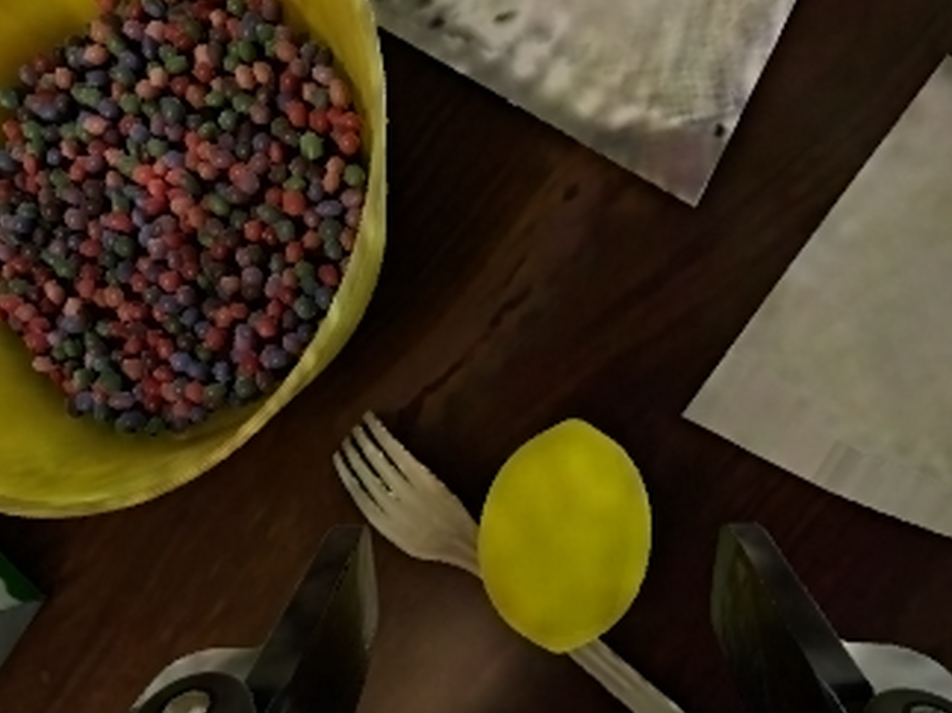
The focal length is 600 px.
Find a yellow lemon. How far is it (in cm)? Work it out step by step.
Position in the image: (561, 537)
Opposite edges: (495, 608), (636, 467)
Apparent size = √((636 - 495)² + (608 - 467)²) = 199 px
Real size ≈ 5.1 cm
Distance = focal length · real size / apparent size = 600 · 5.1 / 199 = 15.4 cm
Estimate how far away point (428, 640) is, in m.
0.196
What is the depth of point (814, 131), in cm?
17.3
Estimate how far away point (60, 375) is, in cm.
18.5
